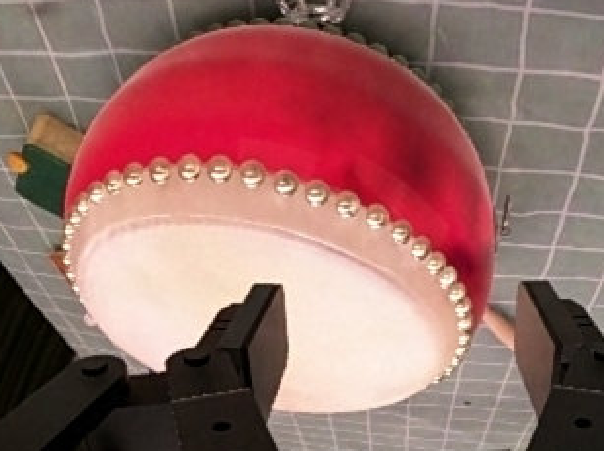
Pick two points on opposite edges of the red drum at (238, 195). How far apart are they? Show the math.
Physical span ~ 20.5 cm
Edges: (80, 144), (492, 279)
Apparent span = sqrt((492 - 80)**2 + (279 - 144)**2) = 434 px
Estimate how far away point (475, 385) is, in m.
0.630
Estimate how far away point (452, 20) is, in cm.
31.6
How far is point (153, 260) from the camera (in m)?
0.267
